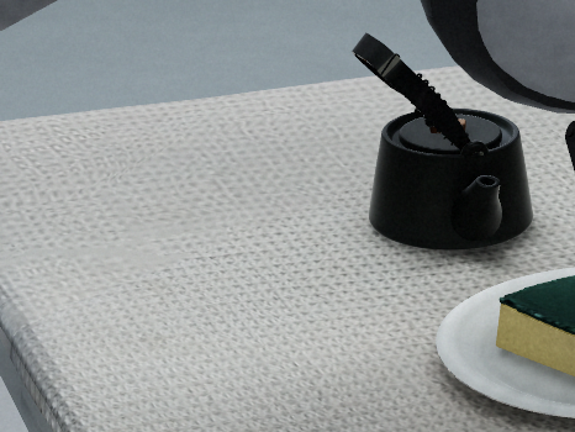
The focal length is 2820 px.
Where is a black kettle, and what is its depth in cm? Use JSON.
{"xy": [413, 201], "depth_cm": 159.4}
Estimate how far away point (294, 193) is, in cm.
168.0
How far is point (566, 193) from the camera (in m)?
1.68
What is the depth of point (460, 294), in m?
1.55
